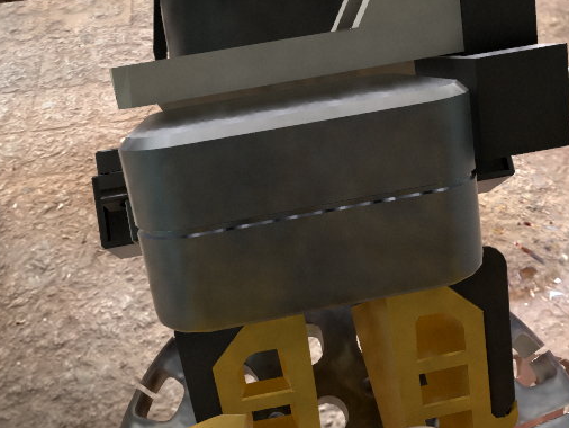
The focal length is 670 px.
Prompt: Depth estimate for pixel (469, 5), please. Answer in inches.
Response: 3.2in.

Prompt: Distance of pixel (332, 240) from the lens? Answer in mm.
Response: 77mm.

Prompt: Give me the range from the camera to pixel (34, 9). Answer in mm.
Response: 731mm.

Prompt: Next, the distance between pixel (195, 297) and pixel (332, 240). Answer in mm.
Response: 17mm.

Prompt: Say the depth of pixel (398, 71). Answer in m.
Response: 0.129m.

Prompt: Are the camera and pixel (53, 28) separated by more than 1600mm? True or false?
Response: False.

